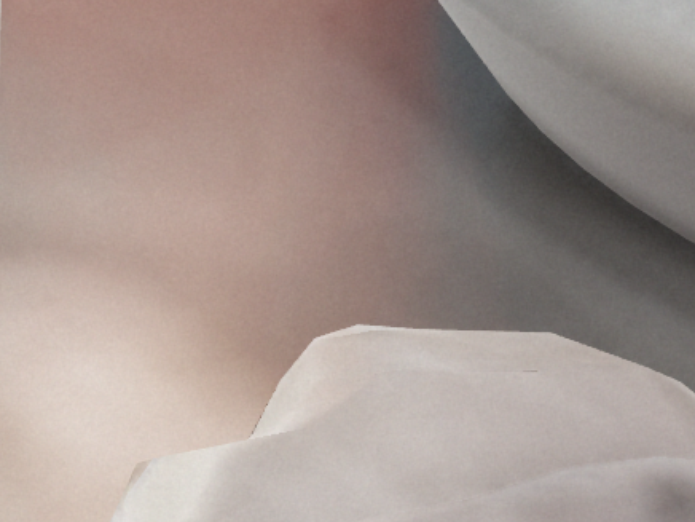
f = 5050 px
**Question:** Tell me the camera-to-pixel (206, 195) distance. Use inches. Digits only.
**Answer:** 23.1

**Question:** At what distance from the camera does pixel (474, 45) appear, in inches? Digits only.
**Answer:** 23.3

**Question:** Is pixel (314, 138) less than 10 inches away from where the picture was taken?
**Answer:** nope

